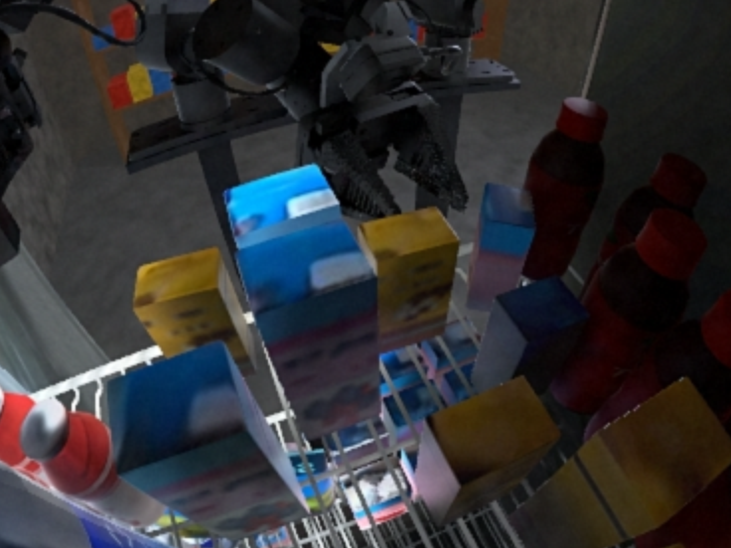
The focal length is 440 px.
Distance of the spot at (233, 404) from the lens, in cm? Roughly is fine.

approximately 13 cm

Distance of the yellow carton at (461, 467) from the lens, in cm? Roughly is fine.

approximately 14 cm

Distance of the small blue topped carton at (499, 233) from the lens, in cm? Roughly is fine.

approximately 24 cm

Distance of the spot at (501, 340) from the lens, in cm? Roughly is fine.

approximately 21 cm

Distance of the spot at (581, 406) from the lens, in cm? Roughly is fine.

approximately 23 cm

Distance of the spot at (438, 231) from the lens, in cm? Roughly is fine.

approximately 23 cm

